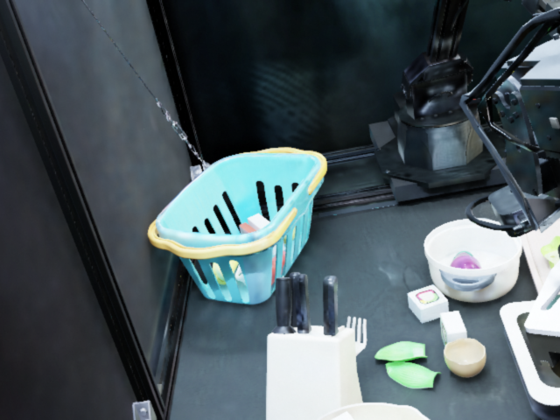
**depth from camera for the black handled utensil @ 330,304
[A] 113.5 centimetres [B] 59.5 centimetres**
B

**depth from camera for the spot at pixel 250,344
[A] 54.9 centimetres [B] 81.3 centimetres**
B

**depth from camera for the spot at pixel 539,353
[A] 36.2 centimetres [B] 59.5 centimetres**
A

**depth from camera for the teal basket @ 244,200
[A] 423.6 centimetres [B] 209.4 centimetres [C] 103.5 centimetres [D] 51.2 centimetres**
C

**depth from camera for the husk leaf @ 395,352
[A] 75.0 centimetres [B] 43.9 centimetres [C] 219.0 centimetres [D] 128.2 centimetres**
A

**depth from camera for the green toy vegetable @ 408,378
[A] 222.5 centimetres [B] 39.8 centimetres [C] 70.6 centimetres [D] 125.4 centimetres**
C

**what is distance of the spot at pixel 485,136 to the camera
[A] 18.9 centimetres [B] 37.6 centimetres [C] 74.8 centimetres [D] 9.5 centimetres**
B

